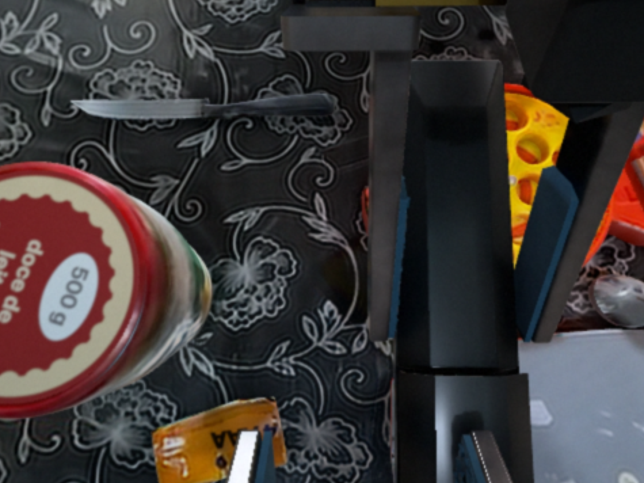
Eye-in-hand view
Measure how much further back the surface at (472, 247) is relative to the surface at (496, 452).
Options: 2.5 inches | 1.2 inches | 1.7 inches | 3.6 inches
1.2 inches
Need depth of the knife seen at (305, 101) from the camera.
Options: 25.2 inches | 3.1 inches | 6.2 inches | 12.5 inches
12.5 inches
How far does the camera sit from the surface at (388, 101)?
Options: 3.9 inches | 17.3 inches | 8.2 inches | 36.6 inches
3.9 inches
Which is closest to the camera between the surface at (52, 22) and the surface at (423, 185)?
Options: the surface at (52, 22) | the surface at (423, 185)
the surface at (423, 185)
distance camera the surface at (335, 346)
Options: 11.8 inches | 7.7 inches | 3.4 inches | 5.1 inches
11.8 inches
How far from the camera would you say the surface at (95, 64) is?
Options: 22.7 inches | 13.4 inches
13.4 inches
